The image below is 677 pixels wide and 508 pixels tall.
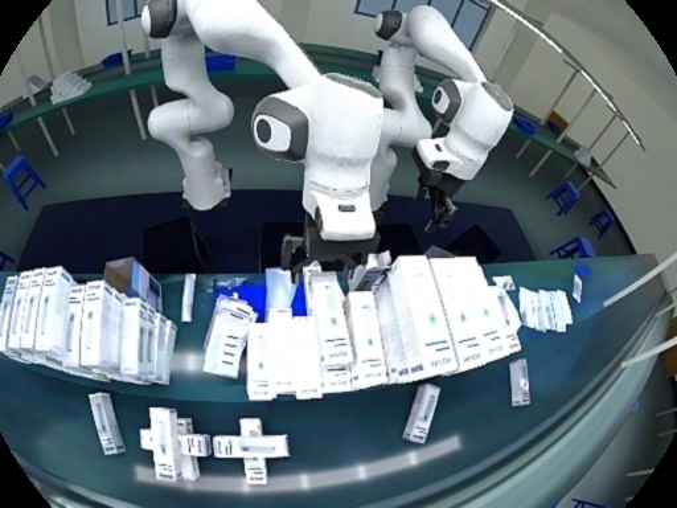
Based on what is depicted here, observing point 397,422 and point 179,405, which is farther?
point 397,422

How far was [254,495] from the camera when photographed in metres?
0.443

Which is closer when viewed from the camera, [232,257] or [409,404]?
[409,404]

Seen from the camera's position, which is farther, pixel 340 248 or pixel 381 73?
pixel 381 73

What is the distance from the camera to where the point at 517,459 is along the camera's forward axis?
570mm

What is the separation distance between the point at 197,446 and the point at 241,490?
18.4 centimetres

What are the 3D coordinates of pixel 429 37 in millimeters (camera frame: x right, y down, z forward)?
(209, -499, 439)

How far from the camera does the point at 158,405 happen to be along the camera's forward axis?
504 millimetres

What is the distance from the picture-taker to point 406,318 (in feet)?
1.125

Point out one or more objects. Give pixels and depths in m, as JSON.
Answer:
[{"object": "tall stack carton", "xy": [368, 355], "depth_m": 0.425}, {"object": "white box", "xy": [327, 336], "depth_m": 0.429}]

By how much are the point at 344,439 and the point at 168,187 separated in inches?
82.22

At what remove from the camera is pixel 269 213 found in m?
1.819

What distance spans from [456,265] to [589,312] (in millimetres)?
1449

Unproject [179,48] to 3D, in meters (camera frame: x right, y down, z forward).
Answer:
(-0.357, -0.460, 0.385)

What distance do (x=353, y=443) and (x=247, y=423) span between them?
280mm

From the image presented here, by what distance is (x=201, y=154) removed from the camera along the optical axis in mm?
670

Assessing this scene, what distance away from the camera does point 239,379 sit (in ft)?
1.963

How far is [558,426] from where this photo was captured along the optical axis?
645 mm
